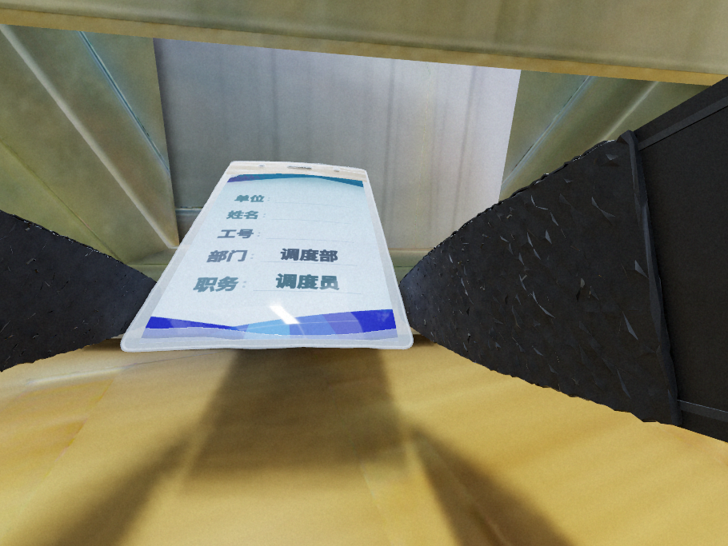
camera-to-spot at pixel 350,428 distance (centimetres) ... 10.0
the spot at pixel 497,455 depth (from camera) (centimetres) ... 9.5
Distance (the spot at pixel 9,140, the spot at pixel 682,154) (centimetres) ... 24.6
